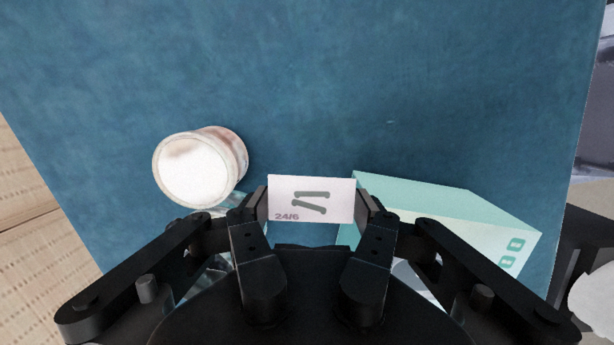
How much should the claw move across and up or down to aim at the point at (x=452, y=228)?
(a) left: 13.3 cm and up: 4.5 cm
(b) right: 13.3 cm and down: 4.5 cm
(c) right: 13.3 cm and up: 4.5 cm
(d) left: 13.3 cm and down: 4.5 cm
(b) right: 13.3 cm and down: 4.5 cm
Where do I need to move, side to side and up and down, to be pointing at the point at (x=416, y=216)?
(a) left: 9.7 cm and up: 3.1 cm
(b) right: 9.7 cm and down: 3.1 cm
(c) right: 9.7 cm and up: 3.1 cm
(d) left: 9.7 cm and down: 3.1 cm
(b) right: 9.7 cm and down: 3.1 cm
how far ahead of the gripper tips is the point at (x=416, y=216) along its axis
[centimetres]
3.5 cm
